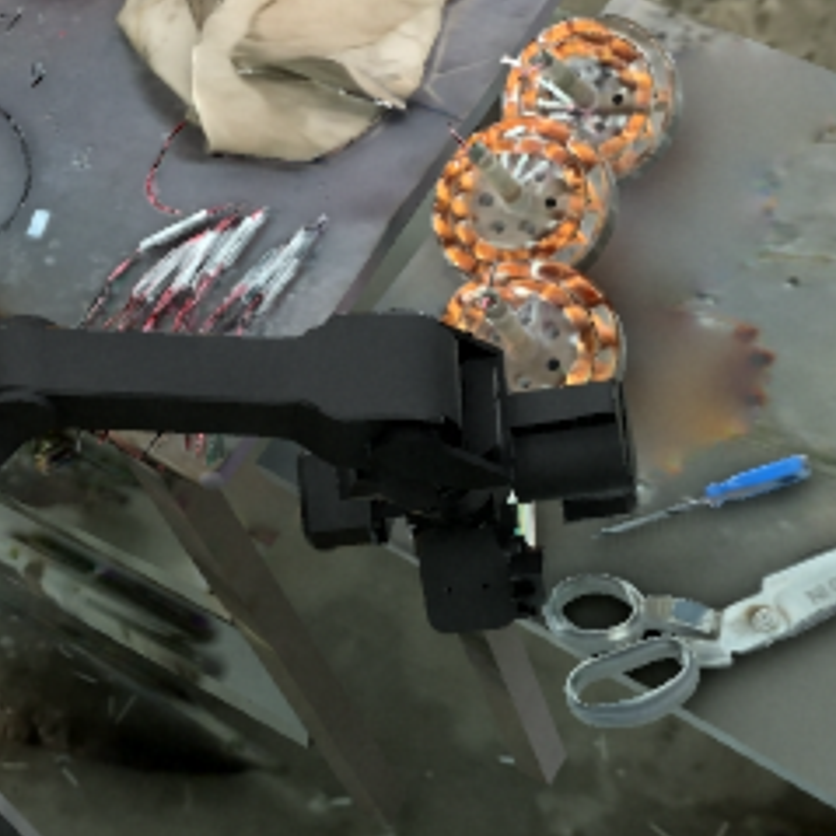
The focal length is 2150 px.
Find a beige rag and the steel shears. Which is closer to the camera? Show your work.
Beige rag: at (316, 82), depth: about 152.3 cm
Steel shears: at (753, 613), depth: about 124.1 cm
Compare the depths: 124.1 < 152.3
Closer: steel shears
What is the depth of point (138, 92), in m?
1.585
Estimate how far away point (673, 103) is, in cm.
143.1
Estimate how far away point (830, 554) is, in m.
1.252
